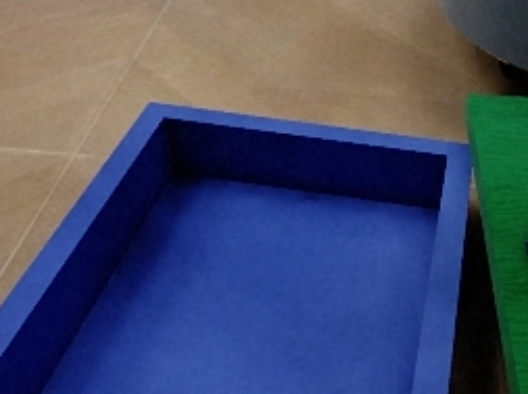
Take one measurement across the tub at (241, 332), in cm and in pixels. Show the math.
True size: about 29.6 cm
Opposite edges: (1, 304), (450, 364)
Apparent size = sqrt((450 - 1)^2 + (364 - 304)^2) = 453 px
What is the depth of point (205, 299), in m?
0.567
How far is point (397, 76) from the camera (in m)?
0.837
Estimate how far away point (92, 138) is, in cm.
71.9
